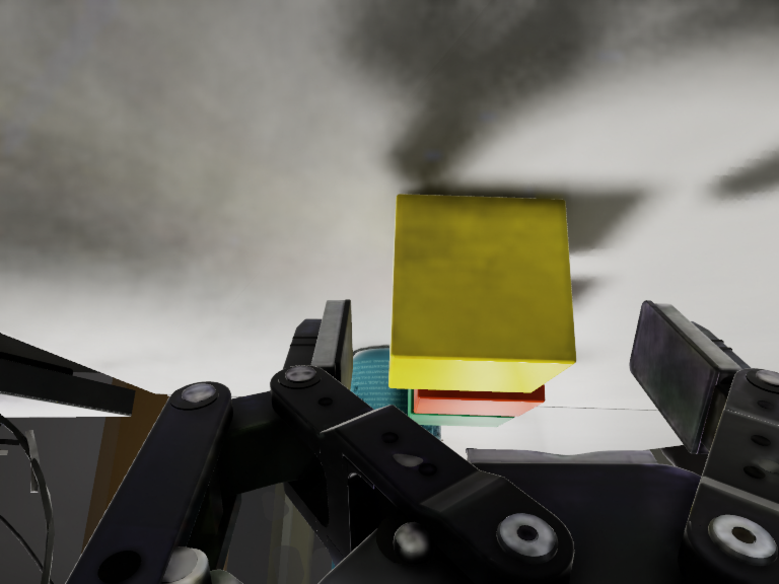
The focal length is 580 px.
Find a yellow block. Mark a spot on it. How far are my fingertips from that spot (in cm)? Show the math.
Where the fingertips would meet: at (487, 317), depth ≈ 16.8 cm
Yellow block: at (517, 326), depth ≈ 15.6 cm
Forward = object depth - fingertip depth = 15.6 - 16.8 = -1.2 cm
Right of the fingertips ≈ 0.6 cm
Down from the fingertips ≈ 0.2 cm
Distance = √(forward² + right² + down²) = √((-1.2)² + 0.6² + 0.2²) = 1.4 cm
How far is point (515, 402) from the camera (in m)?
0.222
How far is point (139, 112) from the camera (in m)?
0.136
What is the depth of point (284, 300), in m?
0.274
